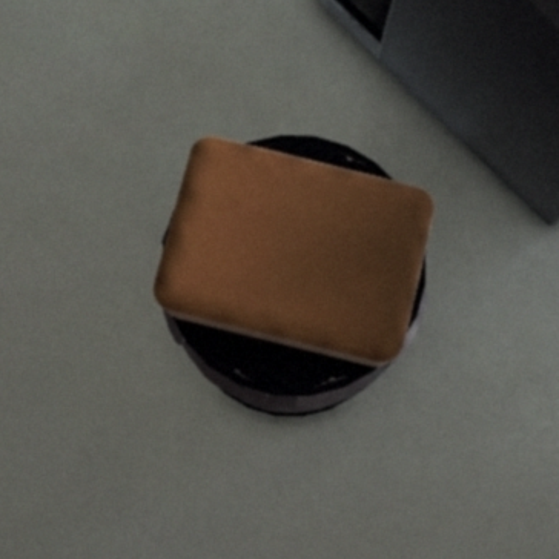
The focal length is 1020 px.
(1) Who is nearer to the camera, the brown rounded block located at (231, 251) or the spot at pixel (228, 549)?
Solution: the brown rounded block located at (231, 251)
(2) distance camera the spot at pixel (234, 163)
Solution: about 55.7cm
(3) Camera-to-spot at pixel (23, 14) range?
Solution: about 93.2cm
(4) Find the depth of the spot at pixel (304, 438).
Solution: about 87.8cm
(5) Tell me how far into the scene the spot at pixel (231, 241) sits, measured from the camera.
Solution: about 55.1cm
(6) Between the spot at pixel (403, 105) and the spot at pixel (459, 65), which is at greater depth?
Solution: the spot at pixel (403, 105)
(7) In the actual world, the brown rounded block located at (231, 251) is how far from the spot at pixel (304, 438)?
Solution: about 36.4cm
